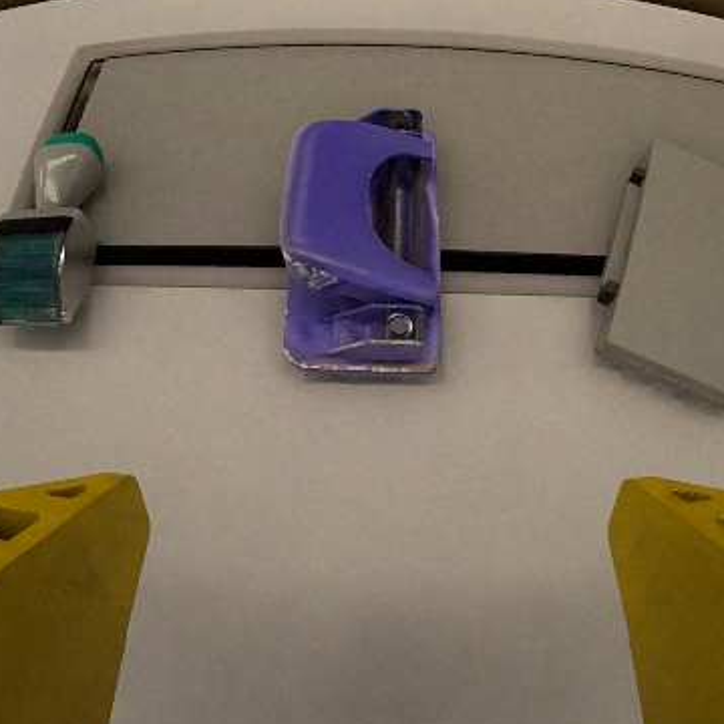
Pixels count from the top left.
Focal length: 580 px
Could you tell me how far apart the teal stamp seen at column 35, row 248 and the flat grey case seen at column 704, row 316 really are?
23.0 cm
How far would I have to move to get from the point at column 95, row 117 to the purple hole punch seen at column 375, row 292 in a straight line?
16.2 cm
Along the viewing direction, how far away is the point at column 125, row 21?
24.6 cm
